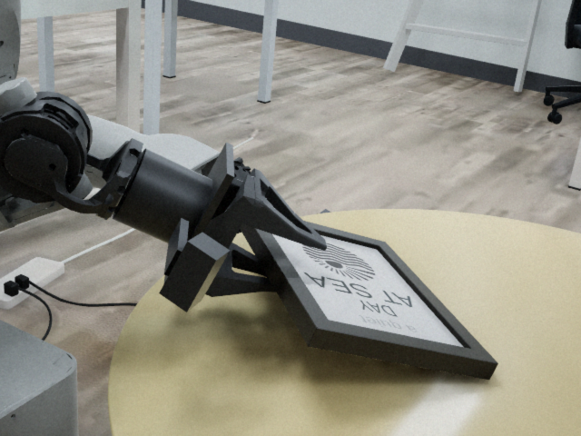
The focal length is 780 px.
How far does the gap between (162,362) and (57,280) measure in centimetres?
161.9

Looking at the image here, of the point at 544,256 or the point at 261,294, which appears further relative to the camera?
the point at 544,256

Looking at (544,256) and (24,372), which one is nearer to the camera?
(544,256)

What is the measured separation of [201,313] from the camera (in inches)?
24.47

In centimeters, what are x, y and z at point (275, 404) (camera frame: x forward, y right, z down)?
(52.3, -1.0, 12.6)

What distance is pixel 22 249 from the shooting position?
2226 millimetres

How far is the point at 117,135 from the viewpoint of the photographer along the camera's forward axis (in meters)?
1.131

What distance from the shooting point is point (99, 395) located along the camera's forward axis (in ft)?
5.417

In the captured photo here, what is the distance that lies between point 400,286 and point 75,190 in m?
0.277

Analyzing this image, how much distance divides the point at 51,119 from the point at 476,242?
460 mm

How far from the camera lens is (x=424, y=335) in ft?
1.883

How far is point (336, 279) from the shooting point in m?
0.612

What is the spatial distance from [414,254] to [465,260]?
0.163 ft

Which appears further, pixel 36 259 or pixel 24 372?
pixel 36 259

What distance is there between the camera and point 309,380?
552mm

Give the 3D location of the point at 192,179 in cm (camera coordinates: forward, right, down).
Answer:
(56.1, -7.0, -2.8)

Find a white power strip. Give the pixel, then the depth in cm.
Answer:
[40,266], 208.0 cm

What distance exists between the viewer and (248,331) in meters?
0.604
